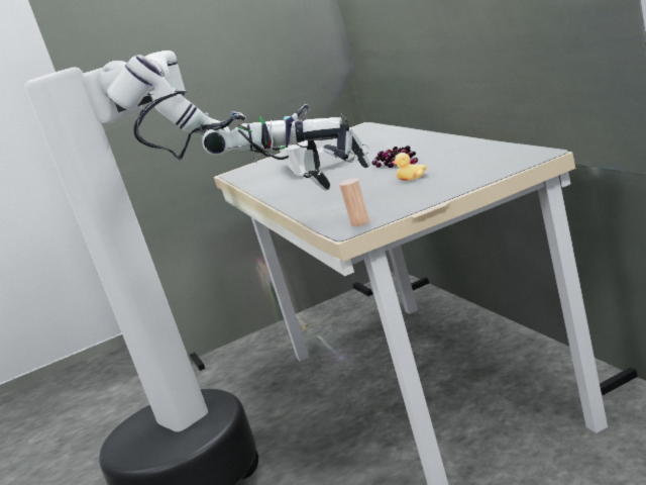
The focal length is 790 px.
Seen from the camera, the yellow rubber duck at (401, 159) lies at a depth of 205 cm.
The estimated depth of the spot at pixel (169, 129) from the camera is 313 cm.
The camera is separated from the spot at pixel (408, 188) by 199 cm.
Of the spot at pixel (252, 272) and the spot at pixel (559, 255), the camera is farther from the spot at pixel (252, 272).
